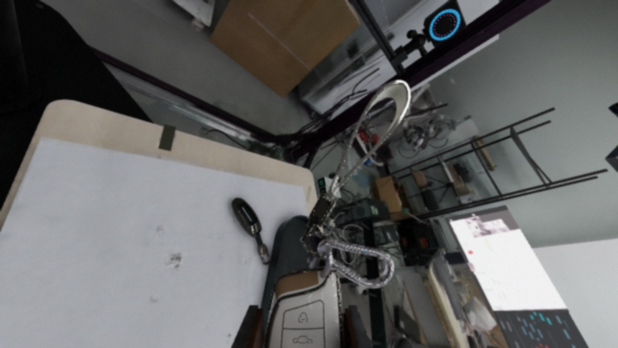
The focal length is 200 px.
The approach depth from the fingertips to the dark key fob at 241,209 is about 0.308 meters.
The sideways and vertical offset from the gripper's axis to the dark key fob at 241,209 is 0.141 meters left and 0.062 meters down.
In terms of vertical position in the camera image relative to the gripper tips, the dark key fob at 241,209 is further up.
